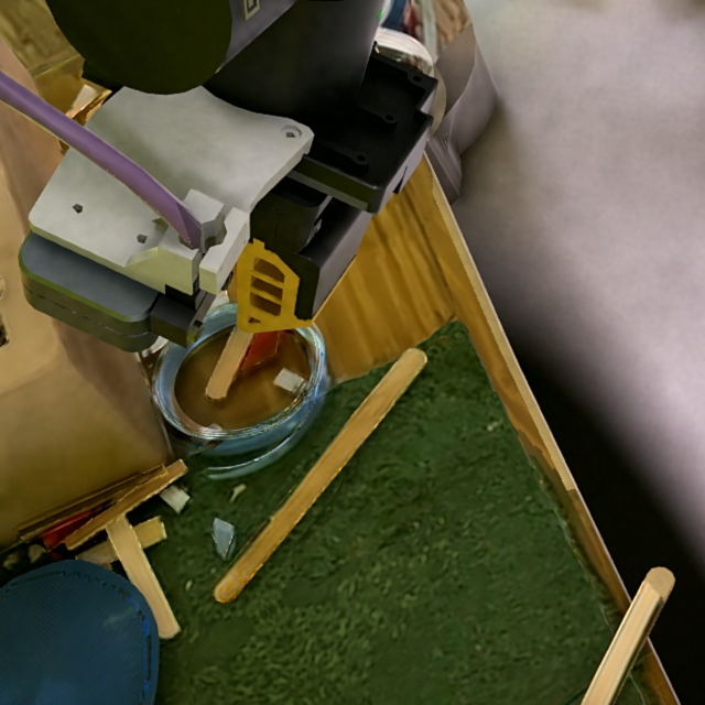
### how far away is the spot at (306,0) from the camera in this shot
A: 152.4 cm
B: 669.5 cm
C: 319.4 cm
D: 72.7 cm
D: 72.7 cm

### I want to know how far the spot at (185,413) is from the camera.
A: 96.5 cm
B: 208.4 cm
A: 96.5 cm

### How far from the camera would you say the craft stick seen at (266,540) is?
A: 92.2 cm
B: 172.4 cm
A: 92.2 cm

### Depth estimate for the spot at (268,148), please.
A: 74.2 cm
B: 104.7 cm
A: 74.2 cm

### Report the depth value at the spot at (334,377).
A: 95.2 cm
B: 51.2 cm
C: 177.1 cm
D: 27.5 cm
A: 95.2 cm

### i need the depth for the short stick seen at (167,626)
A: 91.9 cm
B: 258.2 cm
C: 154.0 cm
A: 91.9 cm

### Say the depth of the spot at (240,626).
A: 162.8 cm
B: 91.3 cm
B: 91.3 cm

### What is the distance between the camera and the spot at (334,577)?
A: 61.2 cm
B: 91.0 cm
C: 135.3 cm
B: 91.0 cm

